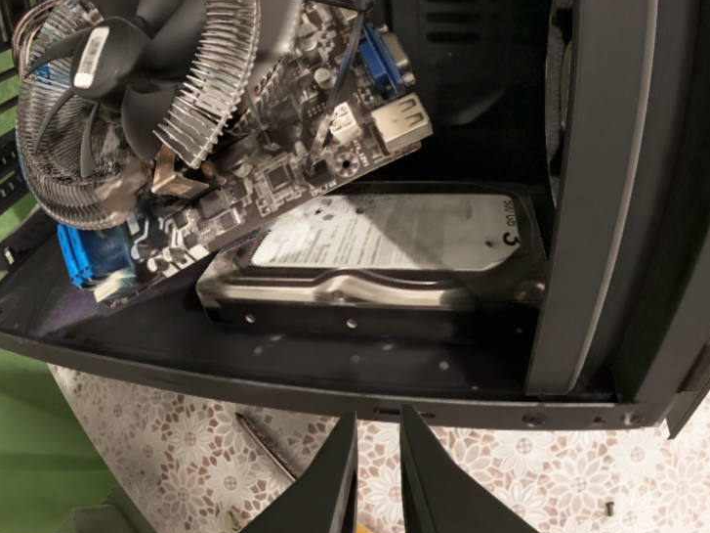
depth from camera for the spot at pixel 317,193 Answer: 0.179 m.
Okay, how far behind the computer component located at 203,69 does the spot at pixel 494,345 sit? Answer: 0.033 m.
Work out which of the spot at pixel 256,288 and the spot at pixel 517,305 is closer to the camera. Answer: The spot at pixel 517,305.
